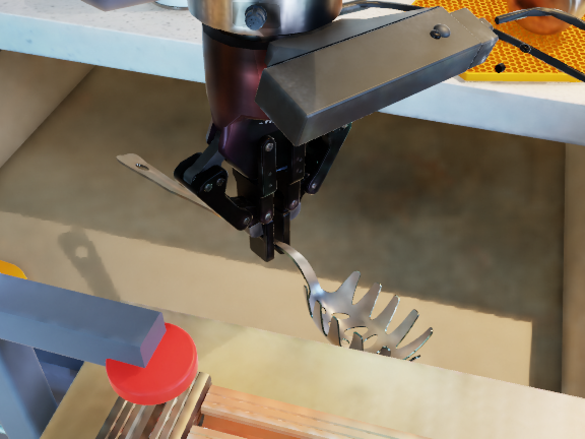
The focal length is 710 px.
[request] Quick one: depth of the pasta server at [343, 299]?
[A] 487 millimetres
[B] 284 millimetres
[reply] [A]
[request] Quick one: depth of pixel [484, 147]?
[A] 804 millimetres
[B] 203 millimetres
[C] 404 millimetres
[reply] [A]
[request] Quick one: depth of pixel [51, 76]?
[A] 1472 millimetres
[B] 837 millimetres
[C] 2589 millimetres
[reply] [B]
